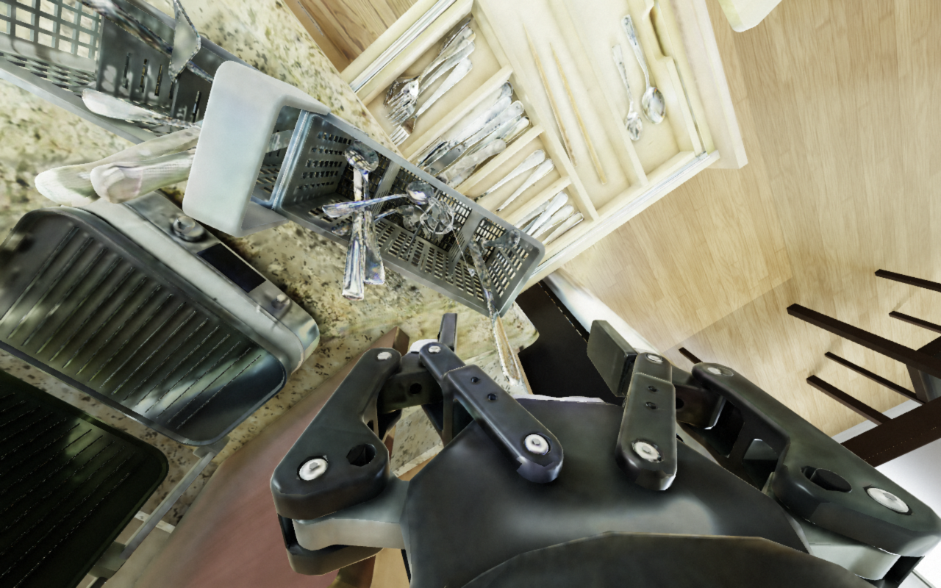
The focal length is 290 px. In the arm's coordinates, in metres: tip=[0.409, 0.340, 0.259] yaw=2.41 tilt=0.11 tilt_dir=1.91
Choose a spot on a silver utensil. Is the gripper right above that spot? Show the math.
Silver utensil: pixel (506, 358)
Where the gripper would land: (473, 229)
Gap right in the picture ≈ 0.017 m
Gap up in the picture ≈ -0.084 m
Picture right, in the arm's axes = (cos(yaw), sin(yaw)) = (cos(2.41), sin(2.41)) = (-0.744, 0.668)
Picture up, in the arm's axes = (-sin(yaw), cos(yaw)) = (-0.668, -0.744)
Move = gap right × picture right + gap up × picture up = 0.017 × (-0.744, 0.668) + (-0.084) × (-0.668, -0.744) = (0.043, 0.074) m
Target = tip + move = (0.409, 0.340) + (0.043, 0.074) = (0.452, 0.414) m
Length of the move = √(0.043² + 0.074²) = 0.086 m
Lined up (within 0.02 m)? 0.086 ≥ 0.02, so no
